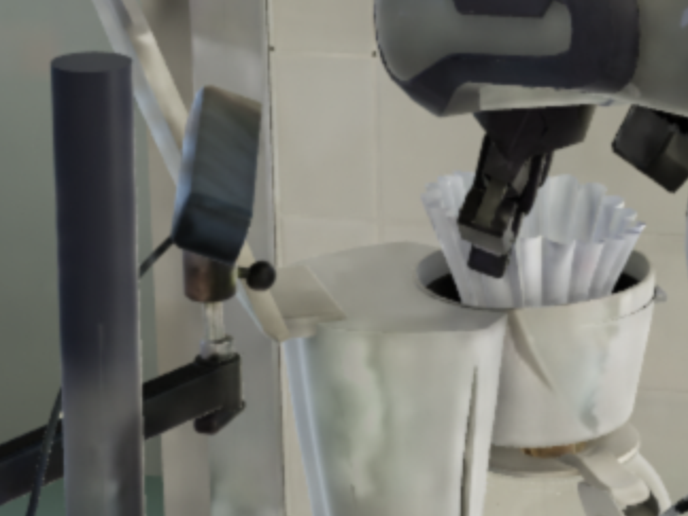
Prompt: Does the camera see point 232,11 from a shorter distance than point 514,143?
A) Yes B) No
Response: B) No

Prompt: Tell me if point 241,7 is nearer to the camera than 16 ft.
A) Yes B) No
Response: A) Yes

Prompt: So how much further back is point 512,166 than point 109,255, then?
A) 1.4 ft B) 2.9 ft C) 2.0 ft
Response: C) 2.0 ft

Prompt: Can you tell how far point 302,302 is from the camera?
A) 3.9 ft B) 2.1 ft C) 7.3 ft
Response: C) 7.3 ft

